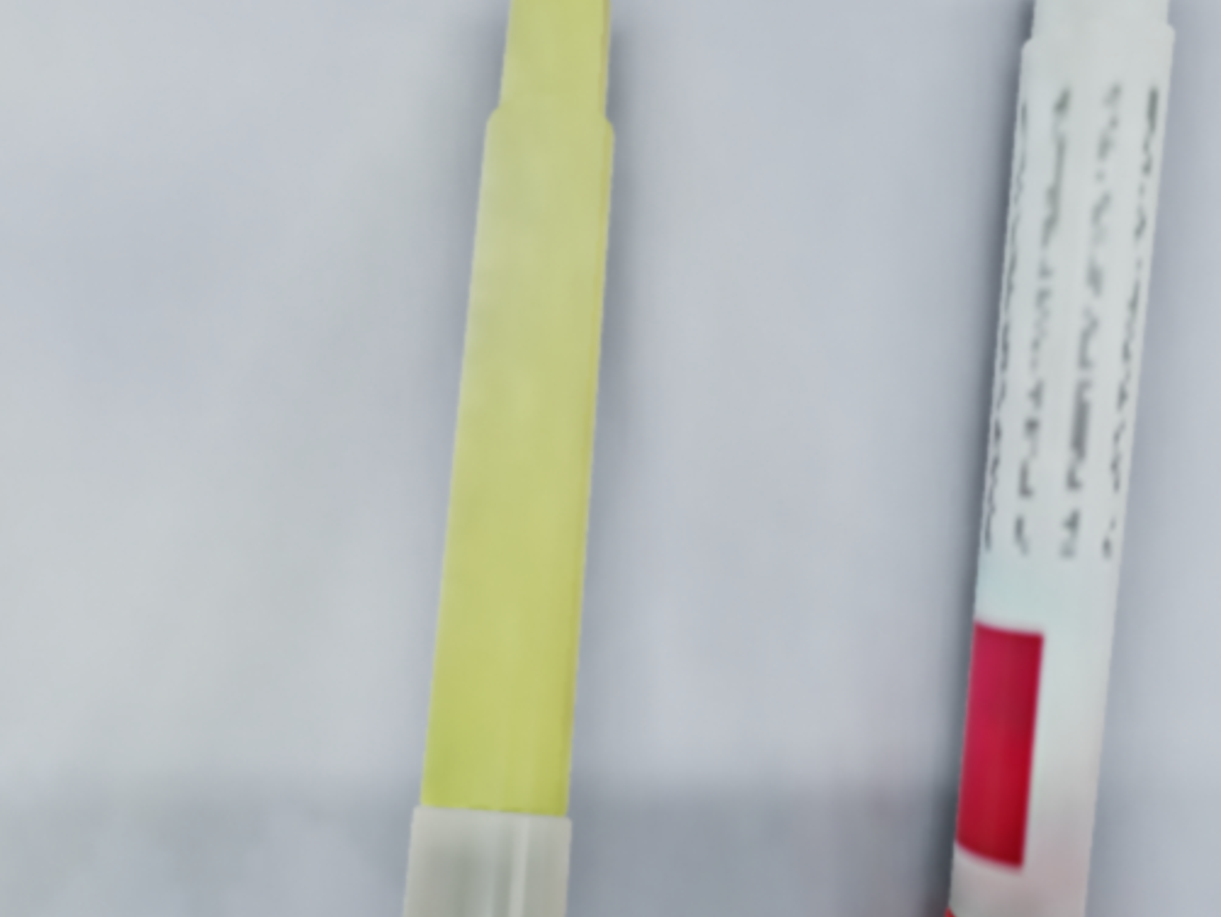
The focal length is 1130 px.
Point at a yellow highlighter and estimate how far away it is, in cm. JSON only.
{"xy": [490, 679], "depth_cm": 10.4}
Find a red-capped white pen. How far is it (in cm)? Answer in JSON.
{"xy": [1078, 20], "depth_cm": 12.0}
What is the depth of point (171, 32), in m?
0.13
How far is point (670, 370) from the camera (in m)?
0.14
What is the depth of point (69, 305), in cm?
13.6
